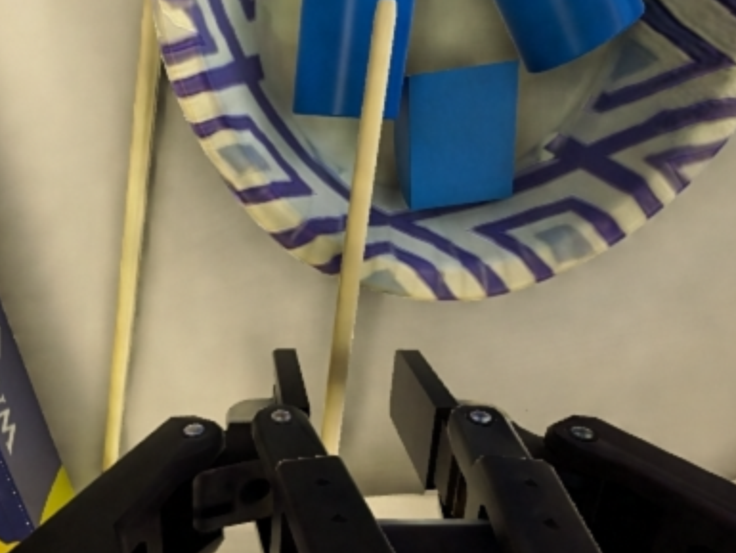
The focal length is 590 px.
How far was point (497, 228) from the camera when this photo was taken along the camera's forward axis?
18.0 cm

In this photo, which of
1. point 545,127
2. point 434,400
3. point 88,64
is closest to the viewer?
point 434,400

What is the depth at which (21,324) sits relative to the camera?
18.1cm

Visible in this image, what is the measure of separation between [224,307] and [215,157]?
64 millimetres

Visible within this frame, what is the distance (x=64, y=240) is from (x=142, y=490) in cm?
11.5

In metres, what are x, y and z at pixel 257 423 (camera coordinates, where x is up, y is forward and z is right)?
(-0.030, 0.119, -0.023)

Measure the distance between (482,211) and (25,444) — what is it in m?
0.160

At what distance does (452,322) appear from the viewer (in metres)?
0.215

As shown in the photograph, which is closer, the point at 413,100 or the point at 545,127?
the point at 413,100

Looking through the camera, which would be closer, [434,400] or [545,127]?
[434,400]

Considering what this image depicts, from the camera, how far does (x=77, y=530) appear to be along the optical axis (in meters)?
0.080

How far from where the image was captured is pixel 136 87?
0.167 metres

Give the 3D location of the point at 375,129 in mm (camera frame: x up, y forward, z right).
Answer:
(33, 140, 0)

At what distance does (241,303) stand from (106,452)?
74 millimetres

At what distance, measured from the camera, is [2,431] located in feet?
0.515

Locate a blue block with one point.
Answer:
(459, 119)

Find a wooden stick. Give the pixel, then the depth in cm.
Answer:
[371, 123], 13.9 cm

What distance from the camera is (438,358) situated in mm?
218

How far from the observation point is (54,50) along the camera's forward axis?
0.163 m
